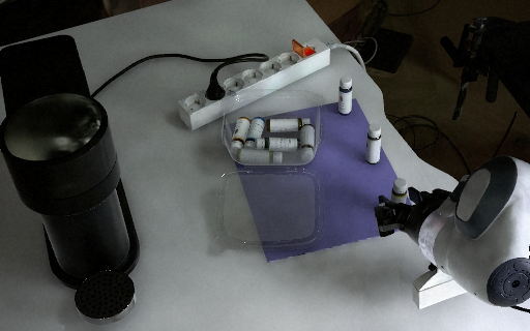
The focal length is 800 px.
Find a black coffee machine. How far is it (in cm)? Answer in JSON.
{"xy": [86, 236], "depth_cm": 116.0}
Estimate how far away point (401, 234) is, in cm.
128.1
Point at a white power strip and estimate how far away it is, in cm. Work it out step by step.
Pixel: (257, 80)
Opposite edges: (274, 57), (288, 84)
Apparent span = √((288 - 274)² + (84 - 57)²) = 30 px
Physical span ≈ 6.0 cm
Depth = focal length × physical span / apparent span = 800 × 6.0 / 30 = 160.0 cm
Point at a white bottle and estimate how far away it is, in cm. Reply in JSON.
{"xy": [307, 131], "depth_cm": 141.4}
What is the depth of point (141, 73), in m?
1.599
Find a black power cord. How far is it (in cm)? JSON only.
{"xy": [221, 66], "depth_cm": 143.5}
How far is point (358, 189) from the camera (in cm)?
134.9
